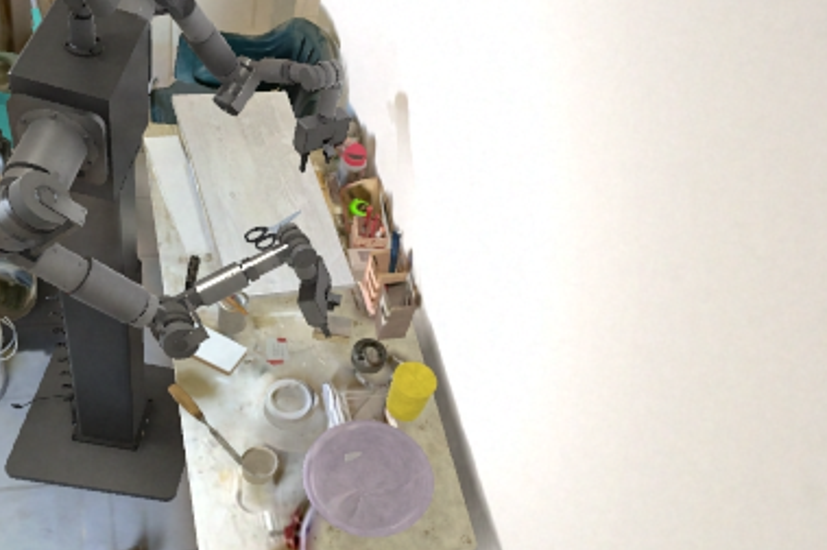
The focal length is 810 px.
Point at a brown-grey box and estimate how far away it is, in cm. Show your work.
Pixel: (396, 315)
Opposite edges: (391, 281), (398, 338)
Span in pixels = √((398 − 391)² + (338 − 281)²) = 57 px
True span ≈ 15.0 cm
Distance from the camera = focal length × true span ÷ span in pixels = 810 × 15.0 ÷ 57 = 213.2 cm
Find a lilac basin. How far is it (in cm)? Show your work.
Pixel: (365, 507)
Opposite edges: (303, 477), (433, 477)
Span in pixels = 433 − 303 = 130 px
True span ≈ 29.1 cm
Distance from the camera = focal length × true span ÷ span in pixels = 810 × 29.1 ÷ 130 = 181.3 cm
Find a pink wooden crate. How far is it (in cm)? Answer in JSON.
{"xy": [374, 273], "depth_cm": 213.5}
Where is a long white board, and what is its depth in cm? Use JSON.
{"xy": [184, 214], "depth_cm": 215.8}
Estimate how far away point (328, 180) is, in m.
2.394
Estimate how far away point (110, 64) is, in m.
1.550
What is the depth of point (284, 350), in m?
2.026
